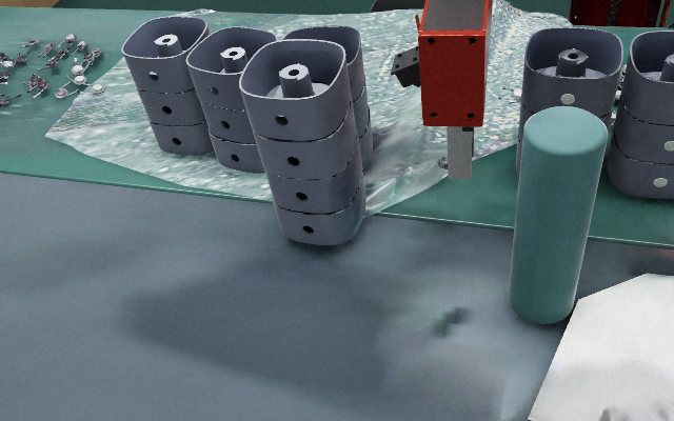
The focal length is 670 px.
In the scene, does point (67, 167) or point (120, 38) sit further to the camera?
point (120, 38)

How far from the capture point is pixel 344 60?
1.753 feet

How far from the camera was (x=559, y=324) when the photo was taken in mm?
542

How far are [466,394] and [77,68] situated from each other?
0.68 metres

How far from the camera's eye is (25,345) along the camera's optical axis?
59.4 cm

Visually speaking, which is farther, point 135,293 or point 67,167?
point 67,167

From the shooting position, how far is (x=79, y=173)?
0.76 meters

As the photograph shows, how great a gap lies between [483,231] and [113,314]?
1.152 feet

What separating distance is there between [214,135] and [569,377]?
0.43 meters

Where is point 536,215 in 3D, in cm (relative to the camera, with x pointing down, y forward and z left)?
(0.3, 46.2, -13.9)

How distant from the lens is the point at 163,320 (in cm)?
59.5

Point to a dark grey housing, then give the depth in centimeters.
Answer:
[641,144], 58.3 centimeters

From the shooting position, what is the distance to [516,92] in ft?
2.42

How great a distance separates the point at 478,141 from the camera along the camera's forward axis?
68.9cm

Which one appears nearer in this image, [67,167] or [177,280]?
[177,280]

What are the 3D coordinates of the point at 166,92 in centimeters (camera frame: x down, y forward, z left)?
(-12.2, 68.6, 17.5)

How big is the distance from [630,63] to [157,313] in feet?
1.53

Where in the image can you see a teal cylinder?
(568, 201)

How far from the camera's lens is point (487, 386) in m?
0.51
